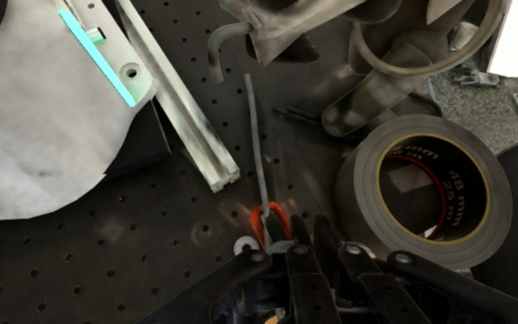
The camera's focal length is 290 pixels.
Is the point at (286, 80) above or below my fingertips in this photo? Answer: Above.
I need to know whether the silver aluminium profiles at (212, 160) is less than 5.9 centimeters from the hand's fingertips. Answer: Nope.
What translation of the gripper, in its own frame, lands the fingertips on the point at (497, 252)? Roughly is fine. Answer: 24 centimeters right, 10 centimeters down and 14 centimeters forward.
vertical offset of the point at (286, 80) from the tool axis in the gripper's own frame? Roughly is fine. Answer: 9 centimeters up.
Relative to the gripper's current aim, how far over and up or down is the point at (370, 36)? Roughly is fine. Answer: 6 centimeters right and 12 centimeters up.
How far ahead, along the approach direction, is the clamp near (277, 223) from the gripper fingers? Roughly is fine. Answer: 4 centimeters.
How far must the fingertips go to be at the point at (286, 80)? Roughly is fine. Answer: 17 centimeters.
